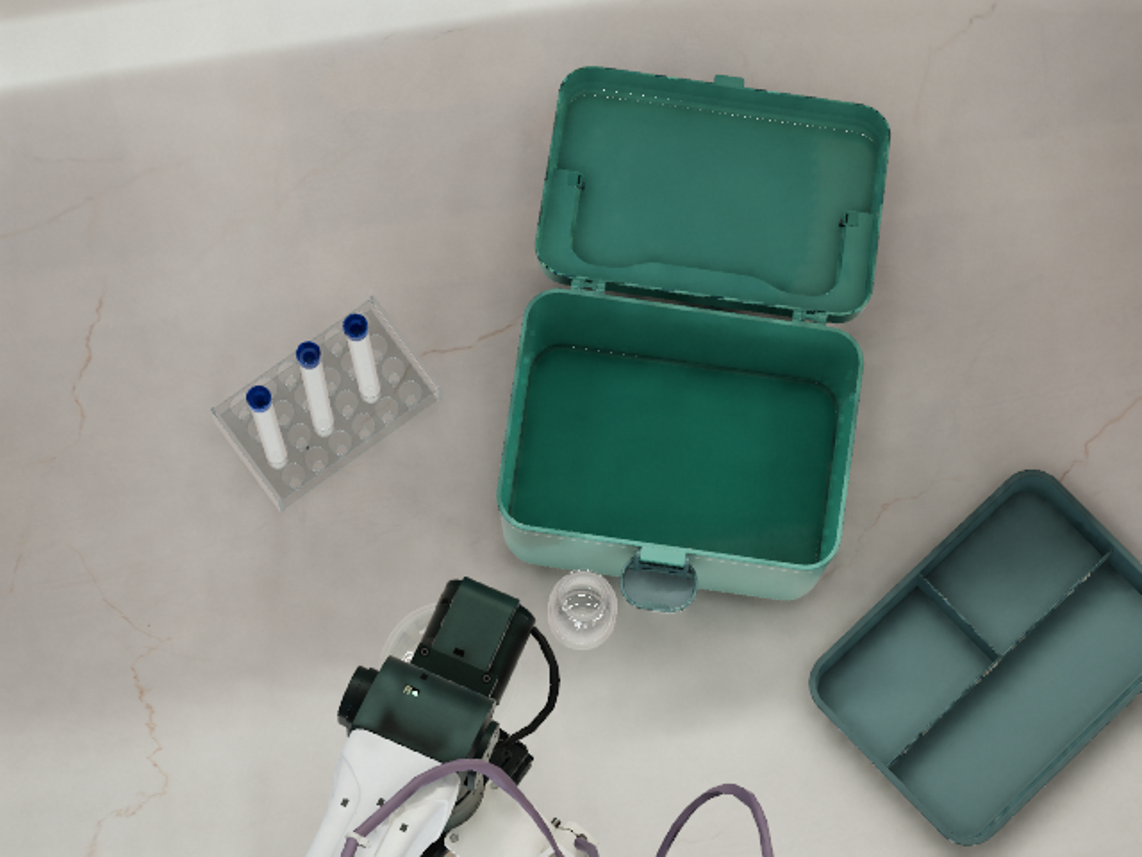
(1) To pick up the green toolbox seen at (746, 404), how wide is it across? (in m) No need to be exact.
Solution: 0.2 m
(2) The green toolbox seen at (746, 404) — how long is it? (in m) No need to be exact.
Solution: 0.4 m
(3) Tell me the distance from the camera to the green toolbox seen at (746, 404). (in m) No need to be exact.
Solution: 2.6 m
